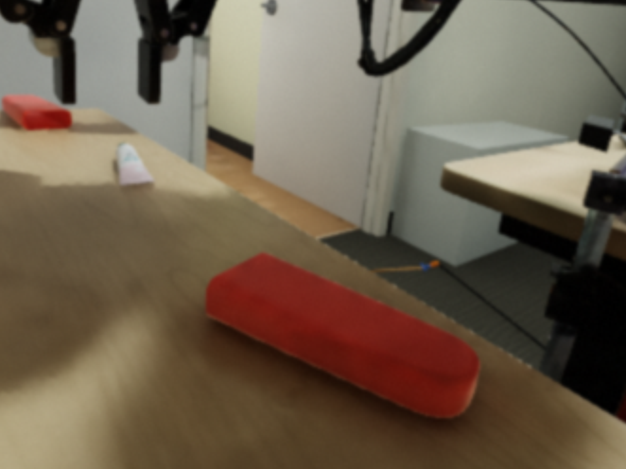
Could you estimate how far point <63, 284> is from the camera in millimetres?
Roughly 242mm.
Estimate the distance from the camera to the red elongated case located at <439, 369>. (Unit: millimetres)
About 179mm from the camera.
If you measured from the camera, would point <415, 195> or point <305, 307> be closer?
Point <305, 307>, I think.
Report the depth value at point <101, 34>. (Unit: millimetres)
Estimated at 1257mm.
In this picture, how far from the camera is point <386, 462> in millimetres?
163mm from the camera.
